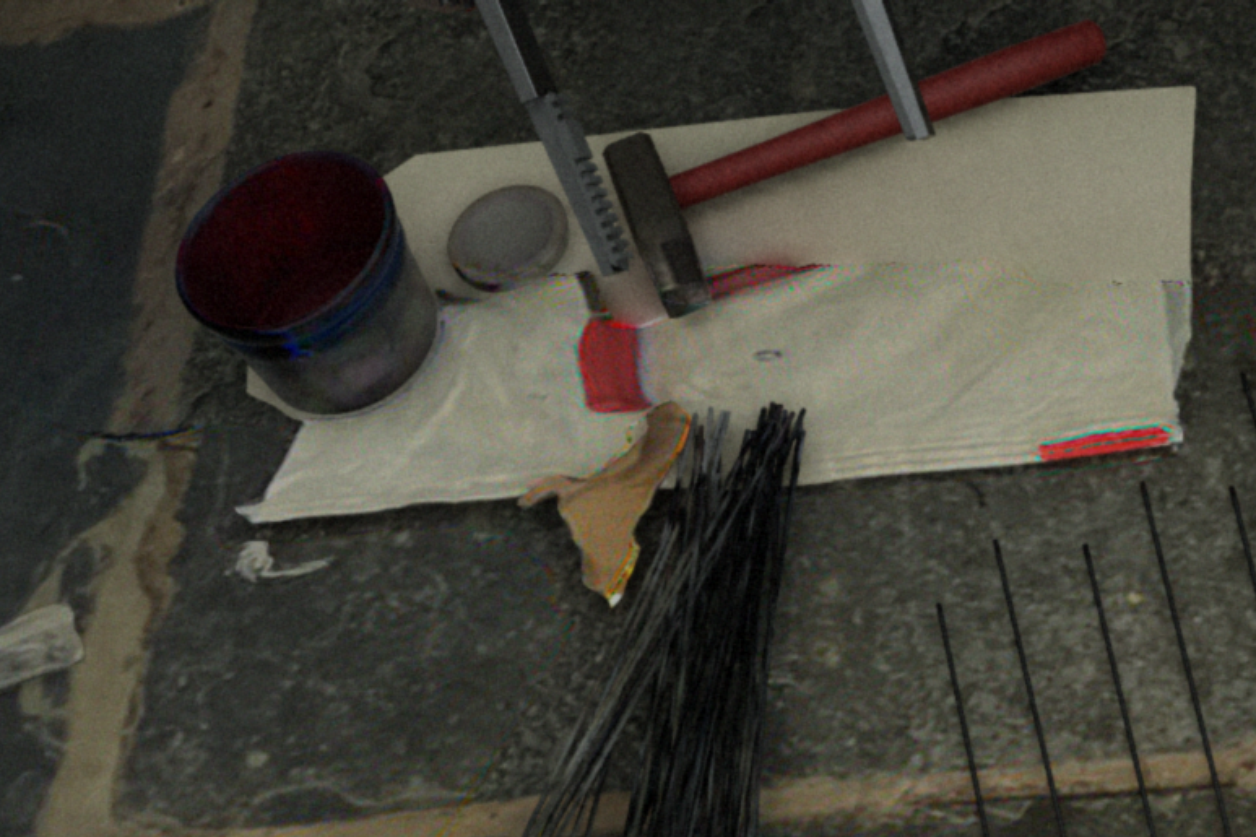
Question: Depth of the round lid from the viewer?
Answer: 97.4 centimeters

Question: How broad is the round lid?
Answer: 5.9 centimeters

